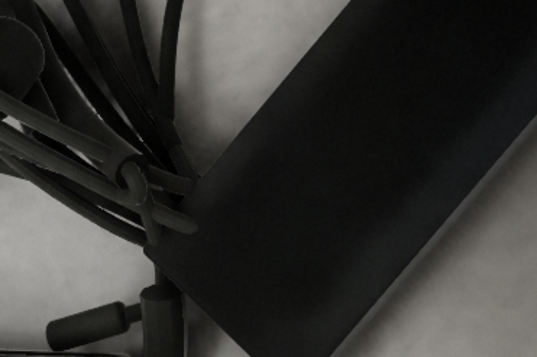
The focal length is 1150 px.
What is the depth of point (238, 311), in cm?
36.6
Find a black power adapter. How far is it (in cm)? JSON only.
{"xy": [411, 70], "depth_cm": 36.5}
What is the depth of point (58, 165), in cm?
37.0
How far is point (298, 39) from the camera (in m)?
0.408
